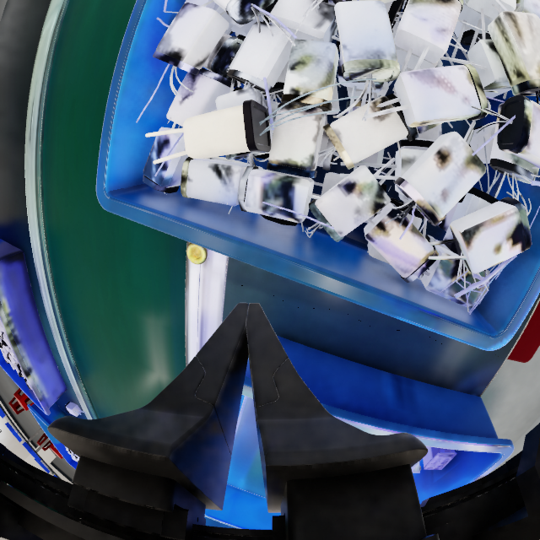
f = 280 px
what is distance of the white electrical component at (458, 167) to the camera
10.4 cm or so.

Report the point-to-point distance between the white motor at (221, 136) and the white electrical component at (458, 167).
They're about 11.9 cm apart.

Estimate the camera's range to the white motor at (221, 136).
Depth: 12.9 cm.

I'd like the distance from the camera to the point at (186, 161).
The depth is 16.8 cm.

is the point at (186, 394) more distant from the lens than the point at (490, 446)
(yes/no)
No.

What's the length of the vector from the point at (33, 157) to the point at (357, 333)?
Straight line: 48.2 cm.

Camera distance of the point at (255, 323)?
That's 9.0 cm.

Where along the depth axis is the point at (110, 323), counting from the camera?
Depth: 34.0 cm.

